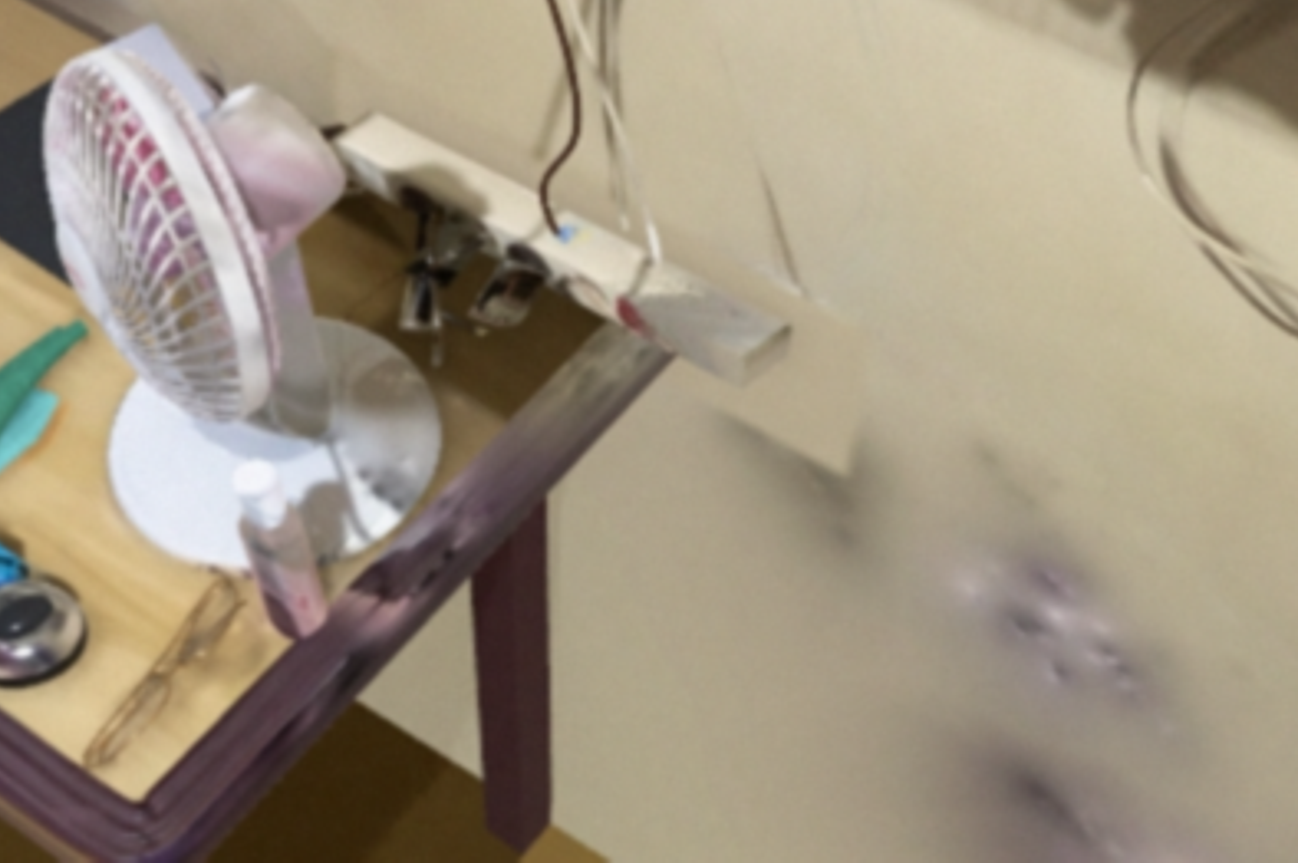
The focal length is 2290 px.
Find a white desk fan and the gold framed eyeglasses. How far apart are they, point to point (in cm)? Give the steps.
White desk fan: pixel (321, 413), depth ≈ 150.3 cm
Gold framed eyeglasses: pixel (219, 620), depth ≈ 142.2 cm
Difference across the image ≈ 13.3 cm
Depth difference = 150.3 - 142.2 = 8.1 cm
Distance = √(difference across the image² + depth difference²) = √(13.3² + 8.1²) = 15.6 cm
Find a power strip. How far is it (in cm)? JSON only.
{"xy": [644, 291], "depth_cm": 156.0}
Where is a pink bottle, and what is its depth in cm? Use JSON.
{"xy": [298, 604], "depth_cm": 140.8}
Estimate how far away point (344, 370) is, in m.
1.551
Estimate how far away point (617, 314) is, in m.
1.577
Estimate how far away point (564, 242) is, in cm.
158.6
